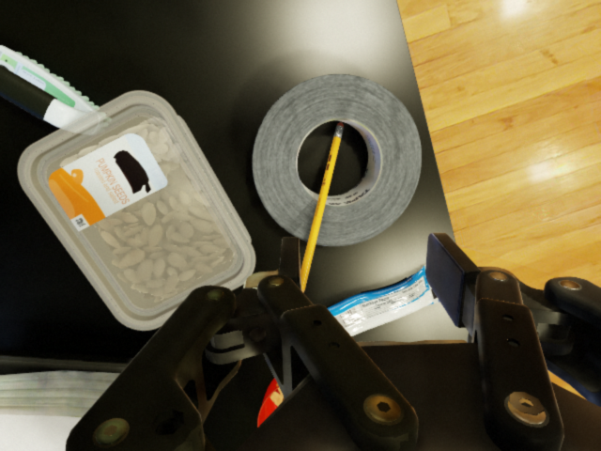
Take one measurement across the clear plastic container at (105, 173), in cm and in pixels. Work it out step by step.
True size ≈ 14.6 cm
Edges: (68, 253), (213, 171)
Size in pixels = √((213 − 68)² + (253 − 171)²) = 167 px
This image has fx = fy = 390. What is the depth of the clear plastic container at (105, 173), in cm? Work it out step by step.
Depth = focal length × true size / size in pixels = 390 × 14.6 / 167 = 34.1 cm
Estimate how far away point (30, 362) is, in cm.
38.3
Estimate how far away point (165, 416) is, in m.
0.075
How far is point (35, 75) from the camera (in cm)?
33.2
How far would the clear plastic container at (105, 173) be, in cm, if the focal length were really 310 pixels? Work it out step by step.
Depth = focal length × true size / size in pixels = 310 × 14.6 / 167 = 27.1 cm
